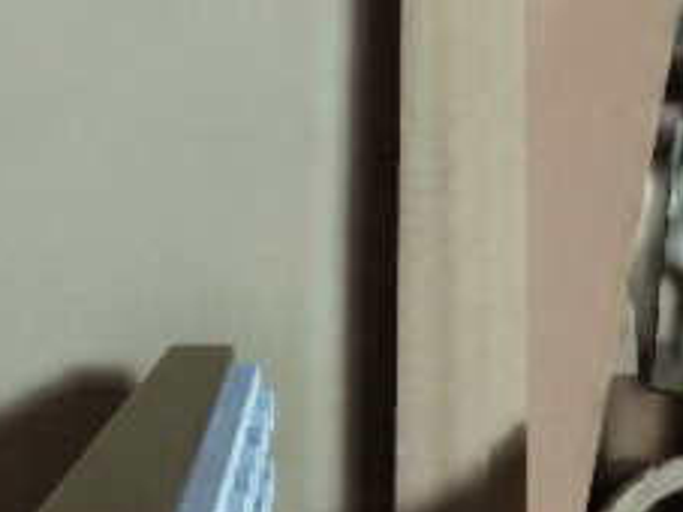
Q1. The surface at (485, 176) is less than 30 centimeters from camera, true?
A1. yes

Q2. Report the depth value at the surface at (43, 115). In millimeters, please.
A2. roughly 148 millimeters

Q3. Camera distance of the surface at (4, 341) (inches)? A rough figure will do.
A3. roughly 6 inches

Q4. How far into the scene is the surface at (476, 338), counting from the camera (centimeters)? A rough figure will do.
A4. roughly 14 centimeters

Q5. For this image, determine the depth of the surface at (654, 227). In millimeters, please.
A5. roughly 331 millimeters

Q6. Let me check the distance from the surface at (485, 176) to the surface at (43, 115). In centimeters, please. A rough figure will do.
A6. roughly 4 centimeters

